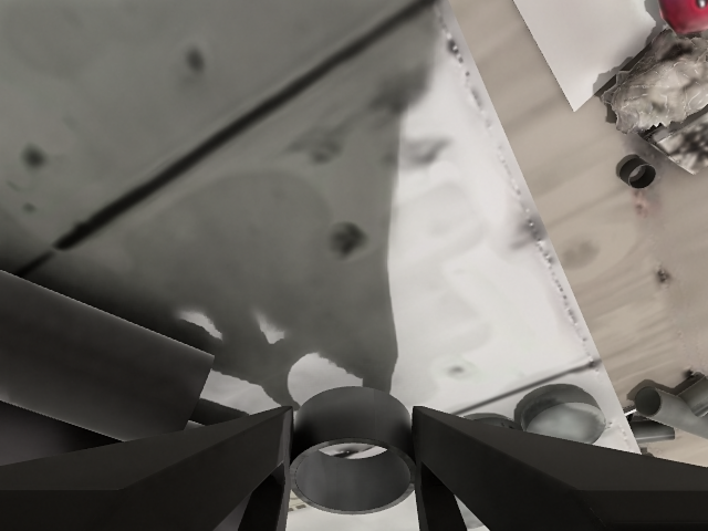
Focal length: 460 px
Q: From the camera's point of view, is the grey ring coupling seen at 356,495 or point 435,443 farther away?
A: the grey ring coupling seen at 356,495
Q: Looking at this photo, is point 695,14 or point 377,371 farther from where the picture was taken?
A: point 695,14
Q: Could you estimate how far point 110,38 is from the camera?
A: around 7.9 cm
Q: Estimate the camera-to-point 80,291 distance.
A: around 10.7 cm
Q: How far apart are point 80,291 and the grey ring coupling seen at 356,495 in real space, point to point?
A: around 8.2 cm
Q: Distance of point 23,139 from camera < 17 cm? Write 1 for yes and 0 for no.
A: 1
